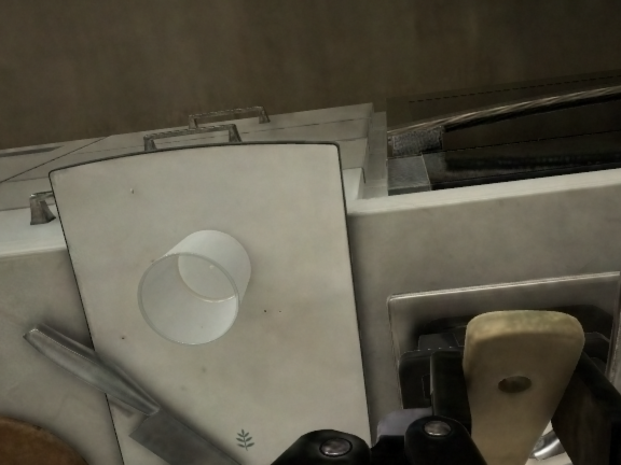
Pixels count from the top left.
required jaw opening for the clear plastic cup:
9 centimetres
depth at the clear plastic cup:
50 centimetres
